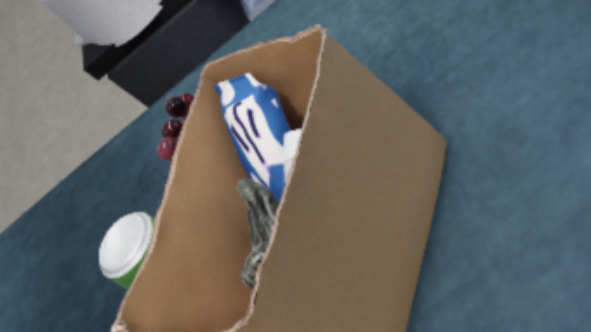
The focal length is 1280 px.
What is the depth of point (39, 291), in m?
1.319
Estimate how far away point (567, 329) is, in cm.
82.8
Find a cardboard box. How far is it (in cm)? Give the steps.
Pixel: (346, 233)
Opposite edges: (168, 175), (420, 264)
Size in pixels = sqrt((420 - 168)**2 + (264 - 175)**2) = 267 px
Physical size ~ 19.8 cm
Depth = focal length * physical size / size in pixels = 1280 * 19.8 / 267 = 94.9 cm
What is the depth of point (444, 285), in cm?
92.4
